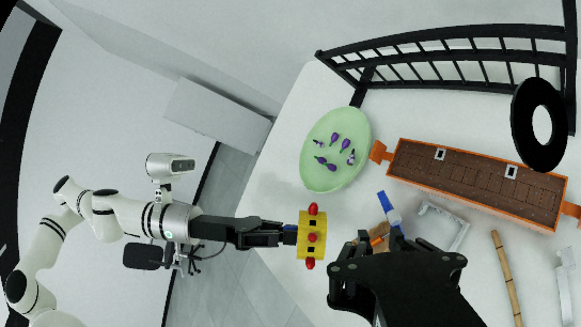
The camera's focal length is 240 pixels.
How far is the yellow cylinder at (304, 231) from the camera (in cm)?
31.3
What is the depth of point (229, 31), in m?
0.74
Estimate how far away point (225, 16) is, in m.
0.62
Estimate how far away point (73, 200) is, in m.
0.30
